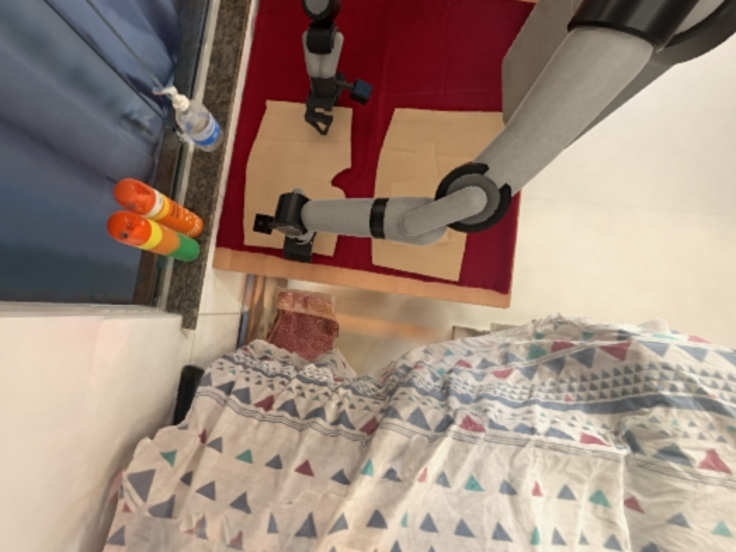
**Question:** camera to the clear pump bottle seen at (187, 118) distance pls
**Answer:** around 24.6 inches

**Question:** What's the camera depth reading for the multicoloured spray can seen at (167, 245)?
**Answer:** around 23.1 inches

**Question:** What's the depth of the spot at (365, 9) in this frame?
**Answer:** around 36.1 inches

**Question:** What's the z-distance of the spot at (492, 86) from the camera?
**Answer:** around 35.8 inches

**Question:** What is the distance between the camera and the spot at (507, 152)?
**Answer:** around 17.0 inches

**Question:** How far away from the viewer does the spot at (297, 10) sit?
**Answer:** around 35.7 inches

